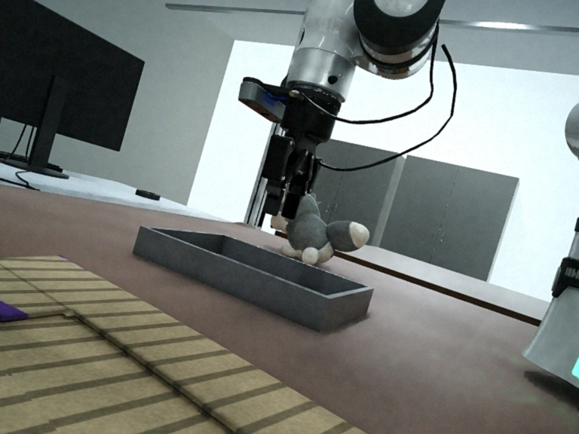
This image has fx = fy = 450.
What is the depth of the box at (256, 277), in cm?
60.6
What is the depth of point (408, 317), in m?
0.748
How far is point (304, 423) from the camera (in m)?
0.257
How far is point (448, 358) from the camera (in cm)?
55.3
